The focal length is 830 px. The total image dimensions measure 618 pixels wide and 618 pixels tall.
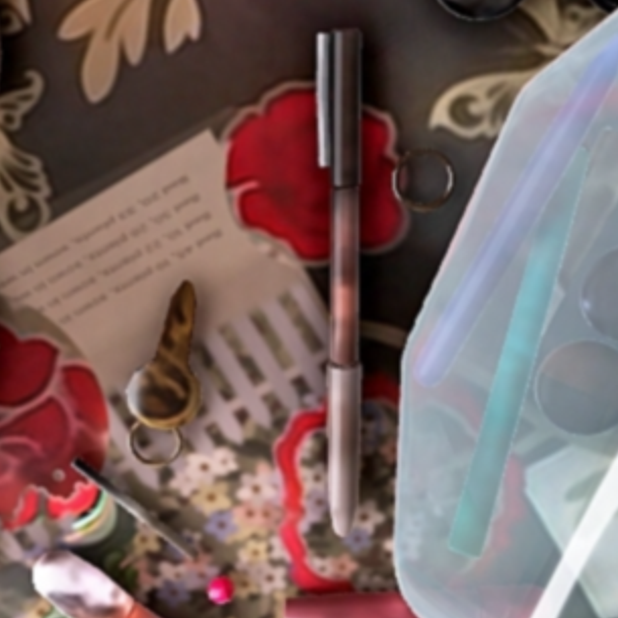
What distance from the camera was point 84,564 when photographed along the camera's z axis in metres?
0.242

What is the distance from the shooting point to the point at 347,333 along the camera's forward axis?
221 mm

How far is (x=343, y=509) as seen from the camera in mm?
236

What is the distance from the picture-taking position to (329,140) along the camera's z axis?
208 mm

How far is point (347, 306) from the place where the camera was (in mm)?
219

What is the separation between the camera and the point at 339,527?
239mm

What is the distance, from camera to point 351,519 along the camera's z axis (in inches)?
9.38

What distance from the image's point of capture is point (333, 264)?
217 millimetres
